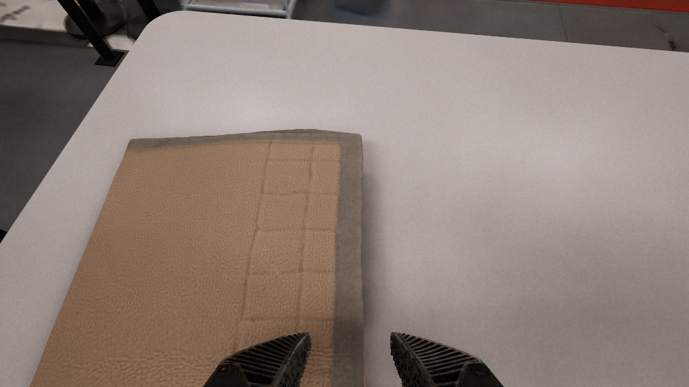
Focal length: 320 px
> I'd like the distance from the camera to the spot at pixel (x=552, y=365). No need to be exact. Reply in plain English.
Its depth is about 8 in.
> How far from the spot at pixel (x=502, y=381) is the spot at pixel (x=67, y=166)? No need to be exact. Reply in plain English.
My estimate is 15 in.
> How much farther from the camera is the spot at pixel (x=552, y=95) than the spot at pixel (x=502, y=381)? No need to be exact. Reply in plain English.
5 in farther.
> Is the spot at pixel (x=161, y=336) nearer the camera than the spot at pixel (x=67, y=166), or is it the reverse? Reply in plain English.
Looks like the spot at pixel (x=161, y=336).
